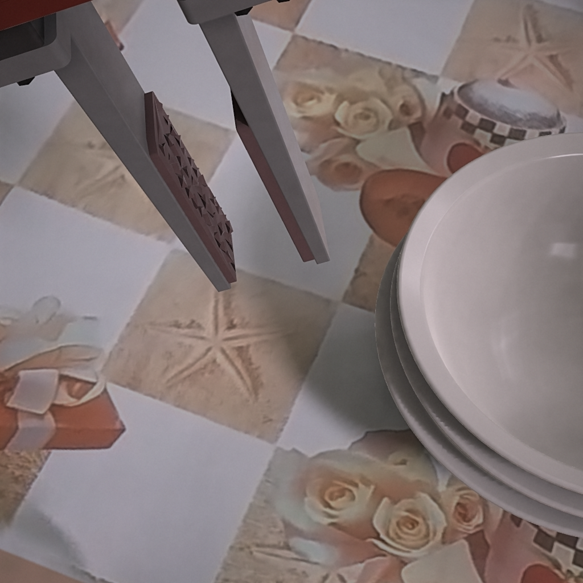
| nearer item, point (x=344, y=443) vs point (x=455, y=414) | Point (x=455, y=414). |
| point (x=540, y=43) depth (from camera) | 508mm. |
| nearer to lens (point (x=459, y=295) / point (x=373, y=85)) | Point (x=459, y=295). |
| foreground pick, point (x=443, y=398) vs point (x=574, y=21) | Point (x=443, y=398). |
| line length point (x=459, y=295) to point (x=344, y=443) | 63mm. |
